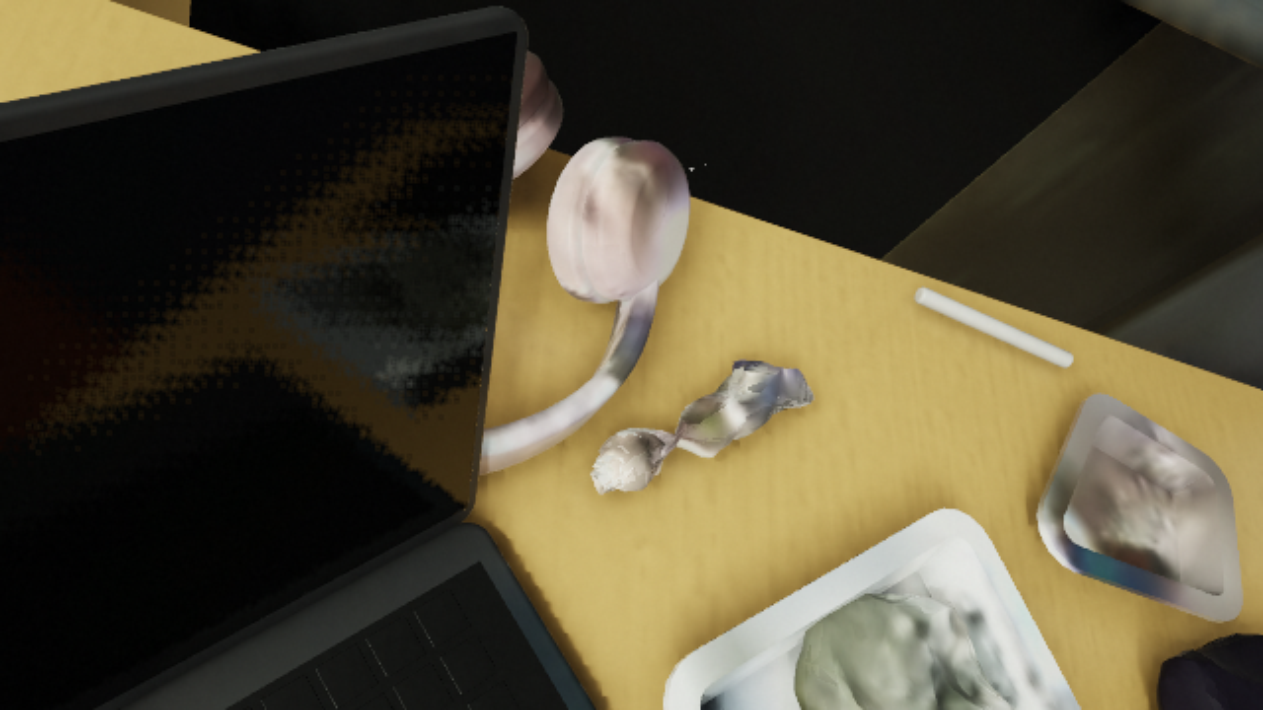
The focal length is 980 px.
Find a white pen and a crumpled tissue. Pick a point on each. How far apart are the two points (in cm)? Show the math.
White pen: at (969, 314), depth ≈ 55.5 cm
Crumpled tissue: at (648, 452), depth ≈ 41.2 cm
Gap in the image plane ≈ 19.5 cm
Depth gap = 55.5 - 41.2 = 14.3 cm
Total distance = sqrt(gap in the image plane^2 + depth gap^2) = sqrt(19.5^2 + 14.3^2) = 24.2 cm
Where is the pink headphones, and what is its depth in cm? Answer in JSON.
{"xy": [614, 257], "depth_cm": 41.6}
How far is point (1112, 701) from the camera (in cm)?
48.4
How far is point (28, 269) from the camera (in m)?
0.192
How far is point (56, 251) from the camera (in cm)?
19.3
